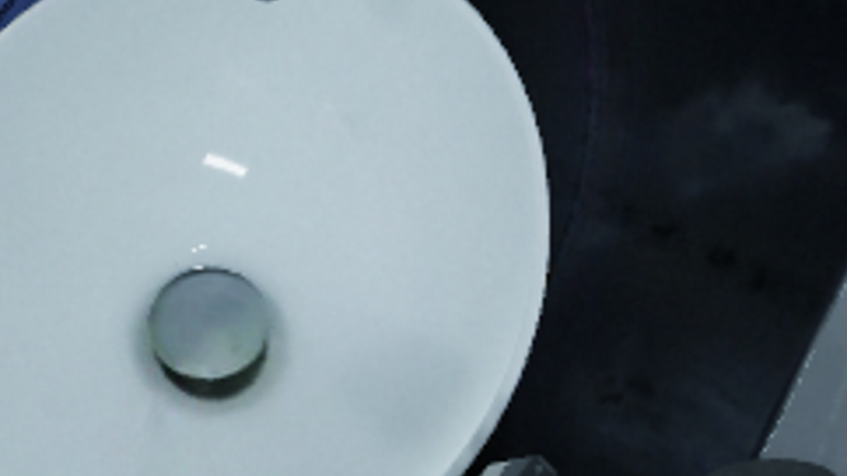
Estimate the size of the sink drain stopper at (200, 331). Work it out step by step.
Actual size ~ 6.7 cm
Endpoints: (168, 364), (251, 280)
Size in the image = sqrt((251 - 168)**2 + (364 - 280)**2) = 118 px
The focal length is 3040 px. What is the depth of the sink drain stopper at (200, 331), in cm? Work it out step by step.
Distance from the camera = focal length * actual size / size in the image = 3040 * 6.7 / 118 = 172.6 cm
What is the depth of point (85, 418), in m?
1.637
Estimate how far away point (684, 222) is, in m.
1.737
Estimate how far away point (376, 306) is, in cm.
167.1
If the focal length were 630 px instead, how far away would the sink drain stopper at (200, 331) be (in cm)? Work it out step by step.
Distance from the camera = focal length * actual size / size in the image = 630 * 6.7 / 118 = 35.8 cm
